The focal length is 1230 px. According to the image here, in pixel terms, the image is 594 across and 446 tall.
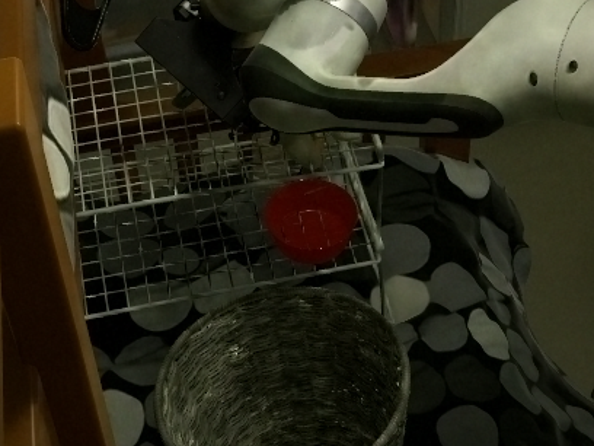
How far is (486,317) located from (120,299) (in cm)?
52.0

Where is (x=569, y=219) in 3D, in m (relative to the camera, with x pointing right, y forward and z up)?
(0.629, 2.906, 0.010)

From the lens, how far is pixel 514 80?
1.059m

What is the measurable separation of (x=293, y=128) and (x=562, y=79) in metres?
0.266

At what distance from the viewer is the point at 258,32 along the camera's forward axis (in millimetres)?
1256

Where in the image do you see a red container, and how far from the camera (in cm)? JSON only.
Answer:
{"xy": [307, 206], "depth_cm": 164.5}

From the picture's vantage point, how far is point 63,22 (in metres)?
1.097

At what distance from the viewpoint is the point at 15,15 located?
78.8 centimetres

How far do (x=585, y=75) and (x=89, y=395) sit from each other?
1.880ft

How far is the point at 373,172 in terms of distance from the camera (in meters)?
1.890

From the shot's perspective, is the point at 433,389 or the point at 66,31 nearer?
the point at 66,31

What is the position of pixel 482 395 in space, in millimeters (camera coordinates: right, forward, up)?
(241, 1642, -224)

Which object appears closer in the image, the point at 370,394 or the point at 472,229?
the point at 370,394

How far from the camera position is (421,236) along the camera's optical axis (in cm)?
182.8

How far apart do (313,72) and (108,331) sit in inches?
27.69

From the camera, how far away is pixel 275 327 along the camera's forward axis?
57.40 inches

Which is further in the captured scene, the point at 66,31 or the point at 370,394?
the point at 370,394

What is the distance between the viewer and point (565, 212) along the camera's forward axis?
115.07 inches

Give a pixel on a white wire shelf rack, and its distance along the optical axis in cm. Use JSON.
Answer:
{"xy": [364, 213], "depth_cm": 161.9}

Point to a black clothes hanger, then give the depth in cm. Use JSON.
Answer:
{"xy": [80, 22], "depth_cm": 111.3}
